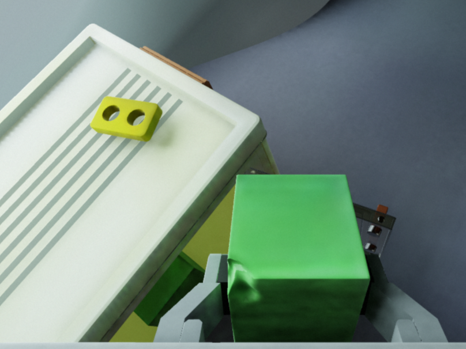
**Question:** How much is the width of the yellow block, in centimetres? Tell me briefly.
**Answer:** About 2.7 cm, judging by the image.

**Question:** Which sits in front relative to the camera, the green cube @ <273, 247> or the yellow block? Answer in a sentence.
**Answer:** The green cube is nearer.

